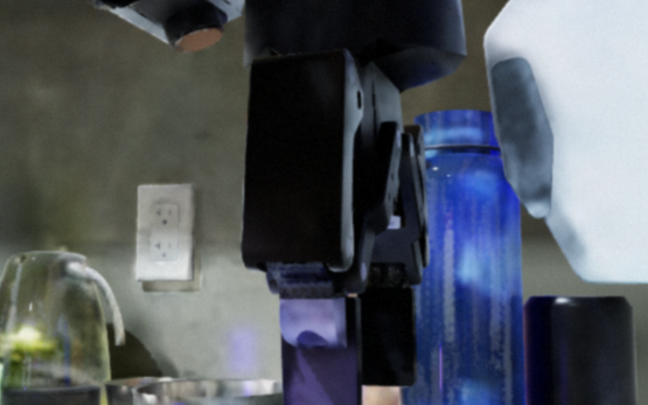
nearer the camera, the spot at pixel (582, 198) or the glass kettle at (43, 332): The spot at pixel (582, 198).
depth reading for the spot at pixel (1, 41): 1090 mm.
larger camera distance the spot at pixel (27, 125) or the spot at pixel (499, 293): The spot at pixel (27, 125).
